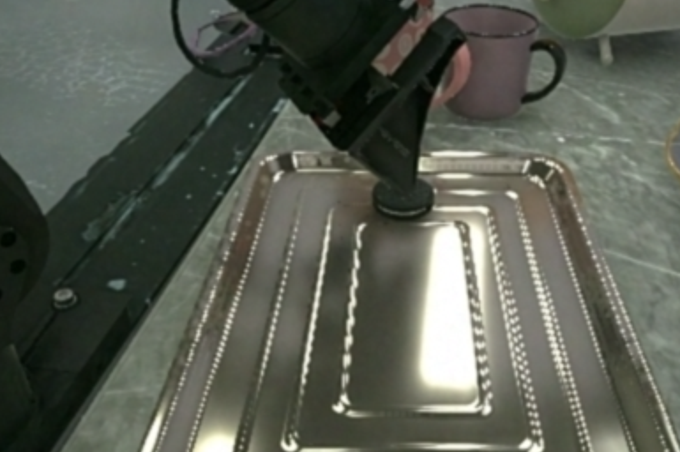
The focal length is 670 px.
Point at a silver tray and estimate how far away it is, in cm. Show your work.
Pixel: (387, 398)
Edge pixels: (172, 361), (651, 369)
Size in the image = sqrt((651 - 172)^2 + (369 - 361)^2) = 479 px
Physical size ≈ 25.2 cm
Distance = focal length * physical size / size in the image = 670 * 25.2 / 479 = 35.2 cm
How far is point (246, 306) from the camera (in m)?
0.40
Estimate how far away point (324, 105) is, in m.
0.39
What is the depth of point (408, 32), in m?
0.54
